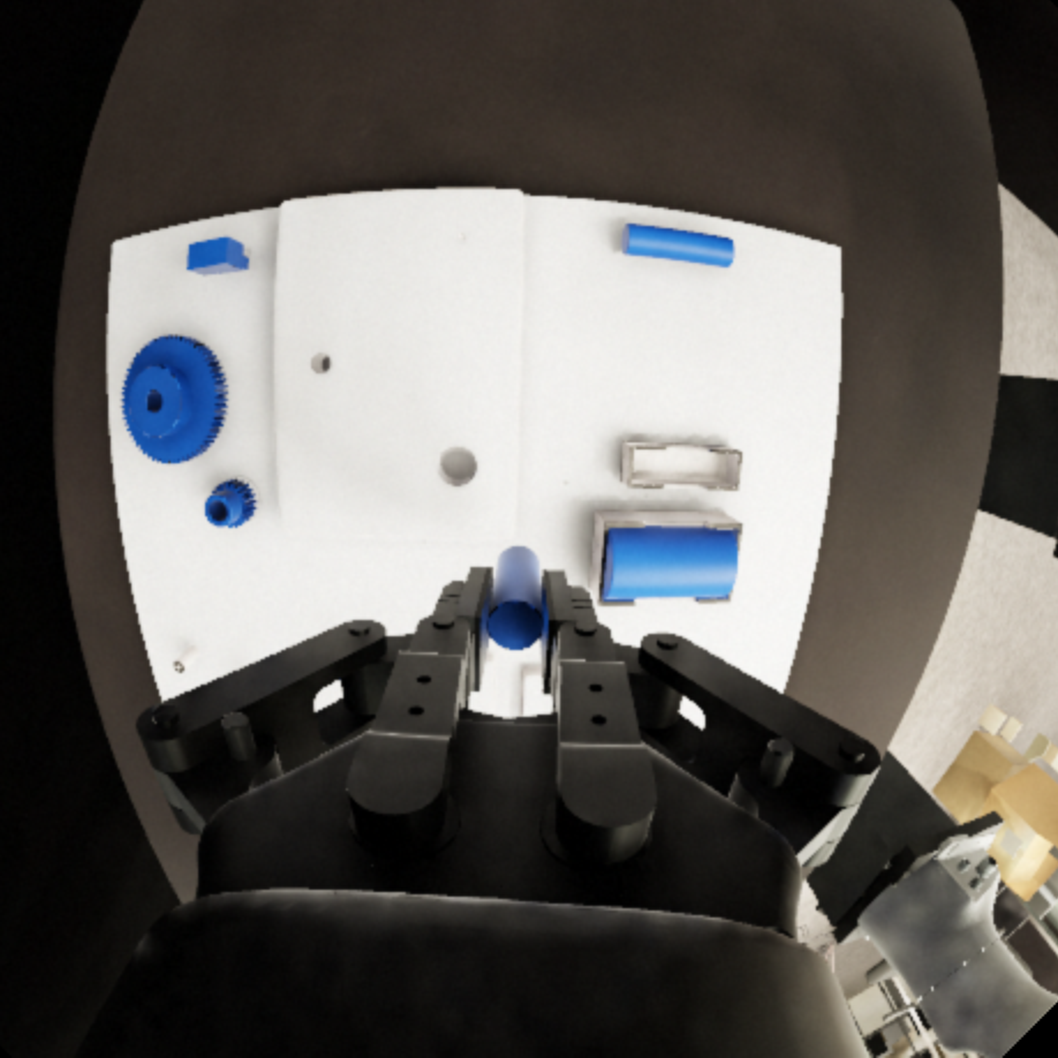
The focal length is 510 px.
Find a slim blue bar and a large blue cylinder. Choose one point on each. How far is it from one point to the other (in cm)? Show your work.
Slim blue bar: at (685, 252), depth ~ 19.2 cm
Large blue cylinder: at (692, 552), depth ~ 20.6 cm
Offset across the image ~ 12.8 cm
Depth offset = 20.6 - 19.2 = 1.4 cm
Distance = sqrt(offset across the image**2 + depth offset**2) = sqrt(12.8**2 + 1.4**2) = 12.9 cm
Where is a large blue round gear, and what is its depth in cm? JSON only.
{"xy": [157, 416], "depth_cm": 19.5}
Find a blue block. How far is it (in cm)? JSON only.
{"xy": [199, 259], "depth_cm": 17.4}
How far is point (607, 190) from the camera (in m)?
0.20
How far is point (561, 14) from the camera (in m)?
0.18
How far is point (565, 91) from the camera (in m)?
0.19
